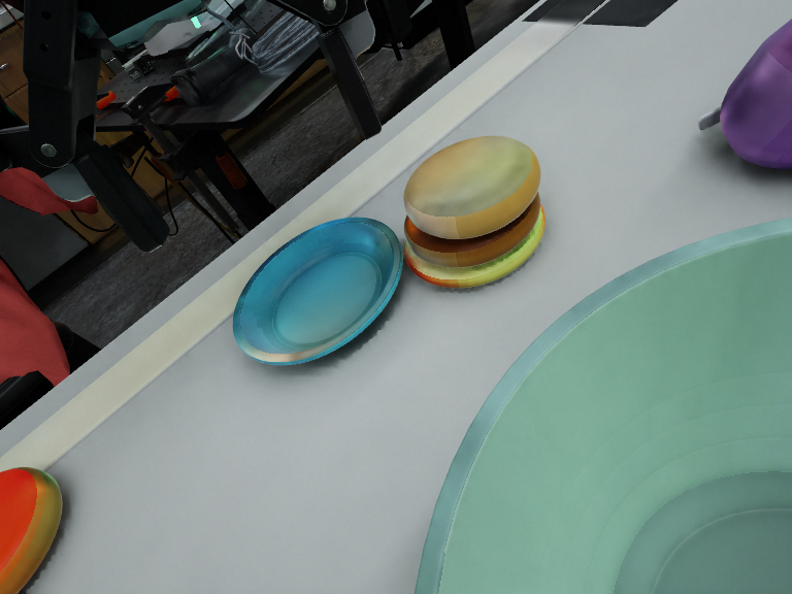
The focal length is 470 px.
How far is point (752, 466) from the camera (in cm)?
13.6
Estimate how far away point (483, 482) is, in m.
0.10
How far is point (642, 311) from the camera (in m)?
0.11
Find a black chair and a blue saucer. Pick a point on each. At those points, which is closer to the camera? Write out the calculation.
Black chair: at (30, 382), depth: about 54.5 cm
Blue saucer: at (288, 299), depth: about 26.6 cm
Comparison: 26.6 < 54.5
Closer to the camera: blue saucer
